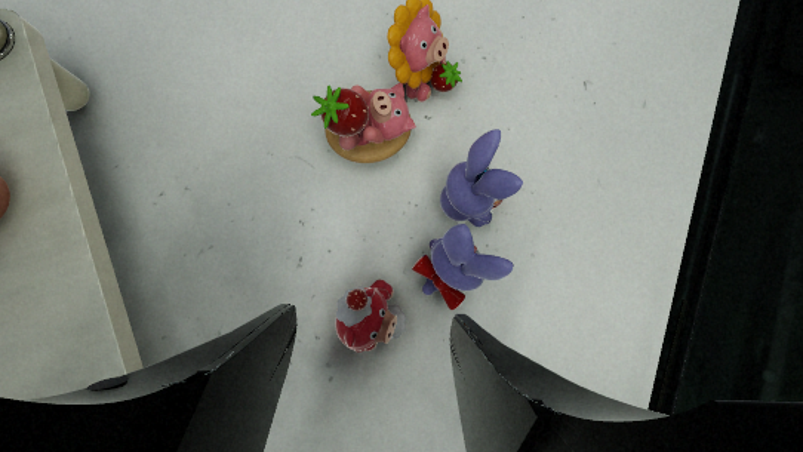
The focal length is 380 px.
Ignoring left-right and up-down, how far ahead of the fingers along the tool axis is the purple rabbit toy @ <454, 261>?
0.059 m
Along the direction of approach, how far does the pink animal toy @ <372, 125> lie ahead of the tips?
0.155 m
is the gripper right of the purple rabbit toy @ <454, 261>
no
Give the horizontal offset in the image from the fingertips to pixel <754, 160>.
right 0.299 m
How far to the side of the end effector does pixel <646, 397> lie?
right 0.186 m
